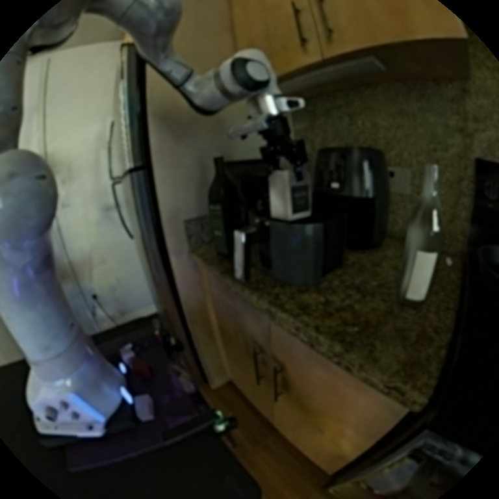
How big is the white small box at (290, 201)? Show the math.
True size ≈ 12.3 cm
Endpoints: (289, 170), (291, 220)
Size in pixels = √((291 - 289)² + (220 - 170)²) = 50 px
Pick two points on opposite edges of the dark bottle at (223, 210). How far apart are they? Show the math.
True size ≈ 27.9 cm
Endpoints: (219, 165), (229, 258)
Size in pixels = √((229 - 219)² + (258 - 165)²) = 94 px
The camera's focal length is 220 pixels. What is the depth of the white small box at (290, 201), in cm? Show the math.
Distance from the camera = focal length · true size / size in pixels = 220 · 12.3 / 50 = 54.1 cm
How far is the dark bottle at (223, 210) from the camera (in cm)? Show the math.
Distance from the camera = focal length · true size / size in pixels = 220 · 27.9 / 94 = 65.3 cm
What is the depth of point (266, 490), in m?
0.499
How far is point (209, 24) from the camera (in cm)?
52.7
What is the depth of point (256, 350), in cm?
61.1
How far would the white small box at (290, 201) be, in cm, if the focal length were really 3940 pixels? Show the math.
Distance from the camera = focal length · true size / size in pixels = 3940 · 12.3 / 50 = 969.2 cm
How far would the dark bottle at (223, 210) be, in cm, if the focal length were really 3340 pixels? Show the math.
Distance from the camera = focal length · true size / size in pixels = 3340 · 27.9 / 94 = 991.3 cm
